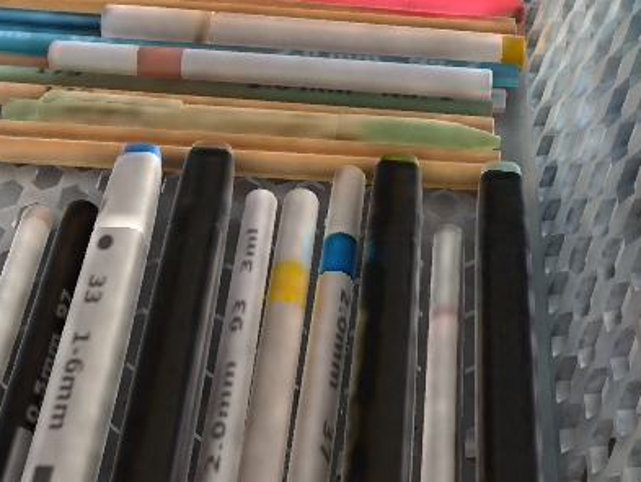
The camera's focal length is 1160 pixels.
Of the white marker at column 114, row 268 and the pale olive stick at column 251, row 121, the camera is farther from the pale olive stick.
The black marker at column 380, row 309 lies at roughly 27 cm from the camera.
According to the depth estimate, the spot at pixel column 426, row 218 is 32 cm from the camera.
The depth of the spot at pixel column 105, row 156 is 33 cm.
